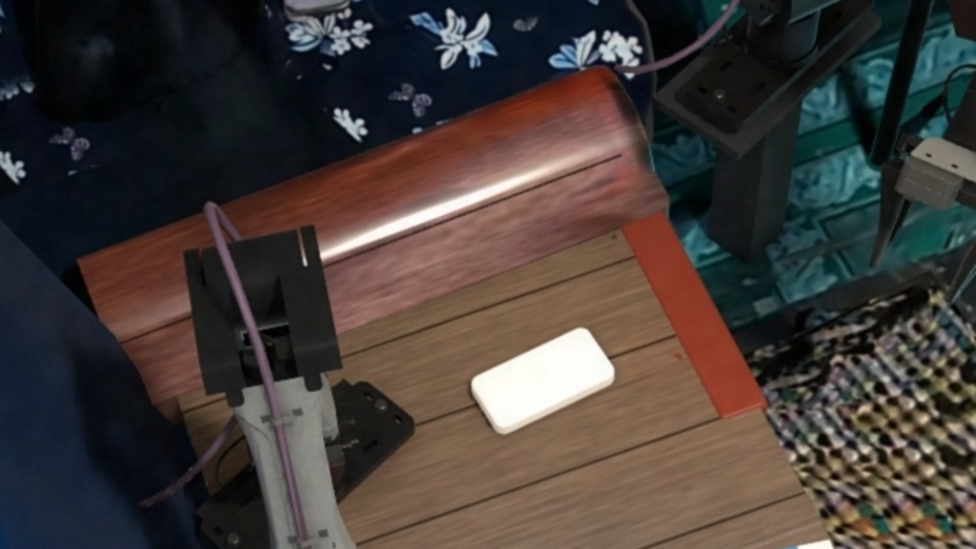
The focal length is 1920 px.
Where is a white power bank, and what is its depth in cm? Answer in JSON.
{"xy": [573, 362], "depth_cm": 168.2}
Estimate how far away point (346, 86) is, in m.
1.86
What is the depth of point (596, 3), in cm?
186.7
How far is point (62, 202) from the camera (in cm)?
183.6
